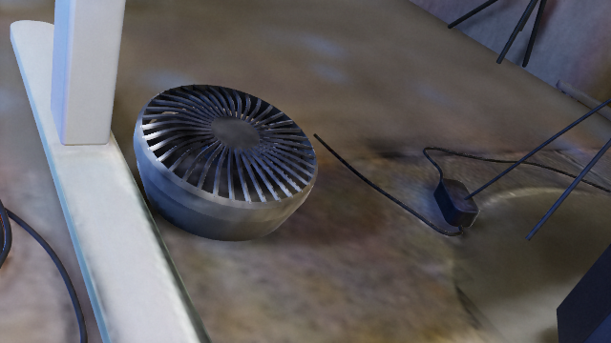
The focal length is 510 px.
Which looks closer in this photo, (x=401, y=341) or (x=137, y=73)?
(x=401, y=341)

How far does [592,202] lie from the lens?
3.038ft

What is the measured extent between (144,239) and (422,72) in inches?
38.38

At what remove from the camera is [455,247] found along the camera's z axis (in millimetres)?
667

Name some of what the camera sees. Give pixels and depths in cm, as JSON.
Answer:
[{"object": "floor fan", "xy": [236, 192], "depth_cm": 52.5}]

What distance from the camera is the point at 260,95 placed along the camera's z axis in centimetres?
87.0

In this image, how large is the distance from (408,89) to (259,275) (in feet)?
2.434

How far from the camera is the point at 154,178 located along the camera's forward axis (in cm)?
50.2

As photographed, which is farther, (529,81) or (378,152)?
(529,81)

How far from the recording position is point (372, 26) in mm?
1516

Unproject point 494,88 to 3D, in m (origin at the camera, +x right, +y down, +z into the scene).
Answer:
(0.506, -0.224, 1.360)

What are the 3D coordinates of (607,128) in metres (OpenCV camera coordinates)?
(0.820, -0.118, 1.375)

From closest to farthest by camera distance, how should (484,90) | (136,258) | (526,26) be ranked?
1. (136,258)
2. (484,90)
3. (526,26)

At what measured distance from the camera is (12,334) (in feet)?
1.259

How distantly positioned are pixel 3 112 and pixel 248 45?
547 mm

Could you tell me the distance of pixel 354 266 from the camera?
57.2 centimetres

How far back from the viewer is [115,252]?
0.440m

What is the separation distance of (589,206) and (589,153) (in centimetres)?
29.5
